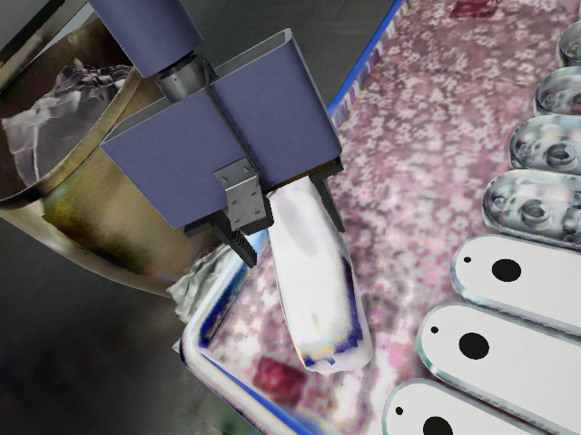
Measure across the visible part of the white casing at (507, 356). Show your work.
True span ≈ 6.6 cm
Opposite edges: (491, 404), (520, 321)
Apparent span = √((520 - 491)² + (404 - 321)²) = 88 px
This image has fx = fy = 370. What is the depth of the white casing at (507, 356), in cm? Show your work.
Distance = focal length · true span / apparent span = 370 · 6.6 / 88 = 27.8 cm
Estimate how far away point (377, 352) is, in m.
0.349
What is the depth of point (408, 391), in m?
0.299
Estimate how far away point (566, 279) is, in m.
0.291
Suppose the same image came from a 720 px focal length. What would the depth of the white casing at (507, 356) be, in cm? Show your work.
Distance = focal length · true span / apparent span = 720 · 6.6 / 88 = 54.0 cm
